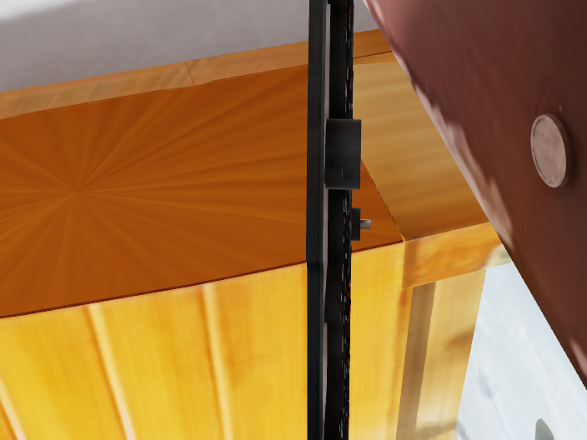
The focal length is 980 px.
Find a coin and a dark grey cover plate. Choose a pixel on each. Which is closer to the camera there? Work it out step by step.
Coin: pixel (547, 146), depth ≈ 27.1 cm
Dark grey cover plate: pixel (326, 32), depth ≈ 11.5 cm
Depths: 11.5 < 27.1
Answer: dark grey cover plate
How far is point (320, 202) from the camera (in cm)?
11.5
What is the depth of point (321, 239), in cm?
11.6
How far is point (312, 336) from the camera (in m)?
0.122
